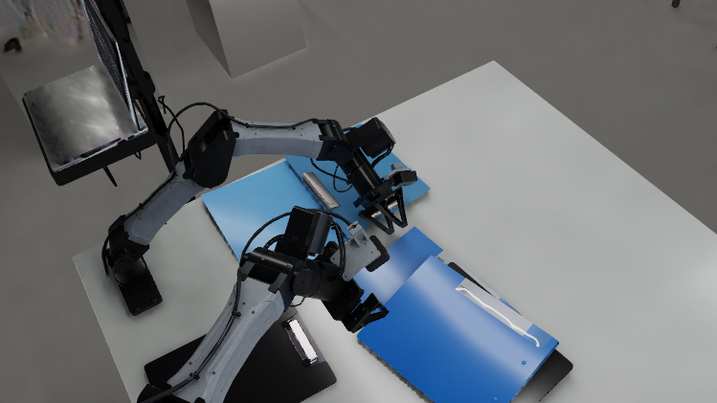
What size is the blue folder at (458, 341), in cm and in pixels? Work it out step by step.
Actual size ≈ 30.4 cm
Opposite edges: (396, 291), (519, 391)
Size in pixels = √((519 − 396)² + (391 − 291)²) = 159 px
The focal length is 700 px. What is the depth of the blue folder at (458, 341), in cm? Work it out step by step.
Depth = focal length × actual size / size in pixels = 700 × 30.4 / 159 = 133.8 cm
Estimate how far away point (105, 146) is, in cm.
161.2
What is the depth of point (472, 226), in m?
1.532
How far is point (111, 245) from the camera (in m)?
1.402
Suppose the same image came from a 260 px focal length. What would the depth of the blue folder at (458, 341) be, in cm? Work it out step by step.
Depth = focal length × actual size / size in pixels = 260 × 30.4 / 159 = 49.7 cm
